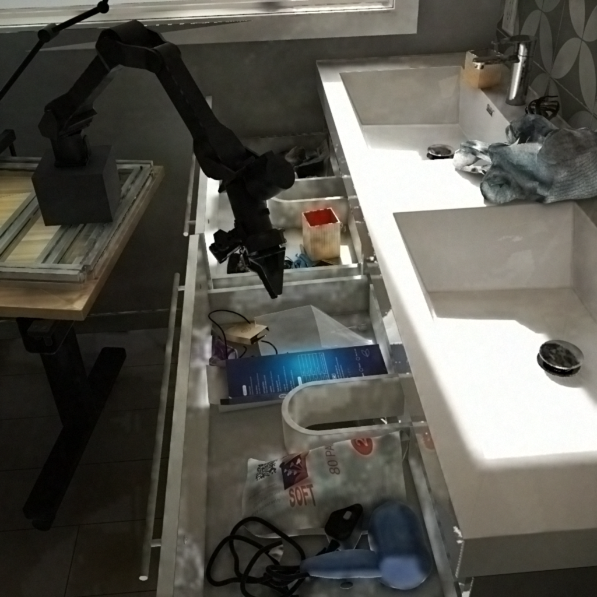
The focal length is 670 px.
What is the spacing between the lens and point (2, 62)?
1801 millimetres

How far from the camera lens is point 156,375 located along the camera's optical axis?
2.171m

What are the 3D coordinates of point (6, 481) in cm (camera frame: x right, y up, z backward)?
(-80.1, -50.2, -184.9)

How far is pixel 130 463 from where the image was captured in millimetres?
1887

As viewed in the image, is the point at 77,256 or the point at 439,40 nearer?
the point at 77,256

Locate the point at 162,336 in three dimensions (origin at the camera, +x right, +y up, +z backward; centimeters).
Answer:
(-47.0, -13.2, -232.7)

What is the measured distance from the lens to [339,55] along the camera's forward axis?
185.8cm

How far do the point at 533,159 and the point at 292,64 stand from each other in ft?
2.932

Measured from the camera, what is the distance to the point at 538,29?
158.1 cm

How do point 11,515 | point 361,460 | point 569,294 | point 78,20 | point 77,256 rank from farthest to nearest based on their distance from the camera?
1. point 11,515
2. point 78,20
3. point 77,256
4. point 569,294
5. point 361,460

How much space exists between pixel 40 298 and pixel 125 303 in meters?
1.043

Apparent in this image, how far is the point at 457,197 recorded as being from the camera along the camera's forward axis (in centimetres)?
122.1

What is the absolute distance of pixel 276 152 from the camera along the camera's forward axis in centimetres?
195.5

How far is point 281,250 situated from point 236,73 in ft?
3.195

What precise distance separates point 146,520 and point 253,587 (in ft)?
0.640

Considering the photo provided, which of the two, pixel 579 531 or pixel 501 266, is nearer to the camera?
pixel 579 531

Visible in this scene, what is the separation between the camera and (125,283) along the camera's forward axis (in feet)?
7.394
